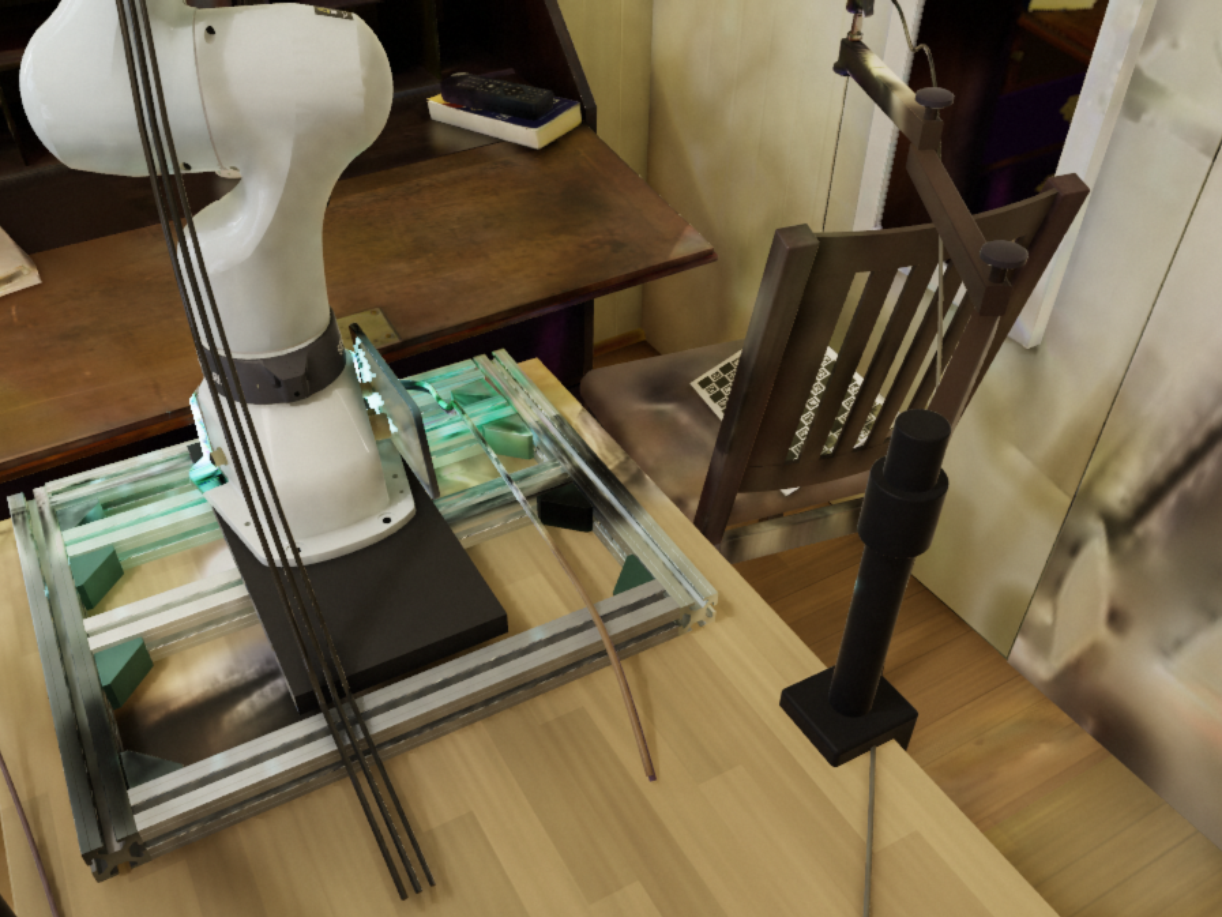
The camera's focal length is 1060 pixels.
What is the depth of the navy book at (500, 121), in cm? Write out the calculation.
True size ≈ 21.1 cm
Edge pixels: (434, 120), (580, 124)
Apparent size = √((580 − 434)² + (124 − 120)²) = 146 px
Depth = focal length × true size ÷ apparent size = 1060 × 21.1 ÷ 146 = 153.2 cm
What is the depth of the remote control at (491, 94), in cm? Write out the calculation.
True size ≈ 16.3 cm
Edge pixels: (440, 84), (551, 107)
Apparent size = √((551 − 440)² + (107 − 84)²) = 113 px
Depth = focal length × true size ÷ apparent size = 1060 × 16.3 ÷ 113 = 152.9 cm
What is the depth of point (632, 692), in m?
0.841
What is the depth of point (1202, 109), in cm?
119.7
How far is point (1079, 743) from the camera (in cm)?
168.1
